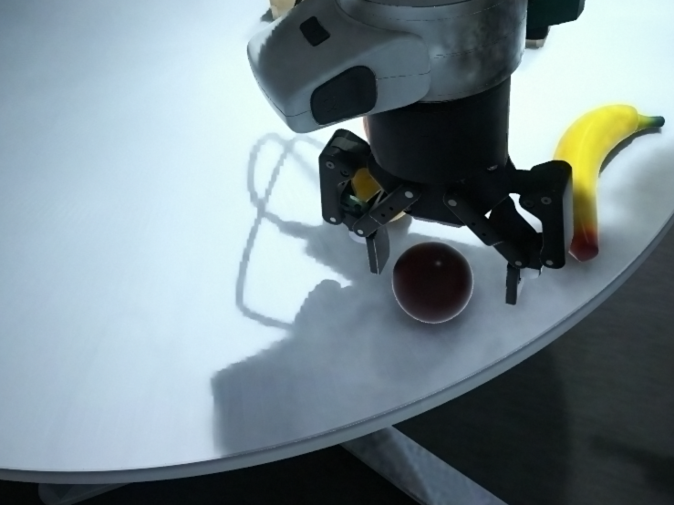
Pixel (26, 88) is how far from the dark plum located at (442, 282)?
Answer: 538 millimeters
Distance from the yellow banana located at (603, 128) to pixel (17, 159)?
Answer: 519 millimeters
Estimate depth: the yellow banana located at (603, 128).
Answer: 536 millimeters
How much deeper does pixel (17, 159) sit in the image than pixel (424, 90)?
Answer: 351 millimeters
Where along the depth axis is the dark plum located at (442, 282), counting from the camera?
Answer: 436 millimeters
Camera-to-pixel (467, 29) range?
Answer: 290 millimeters
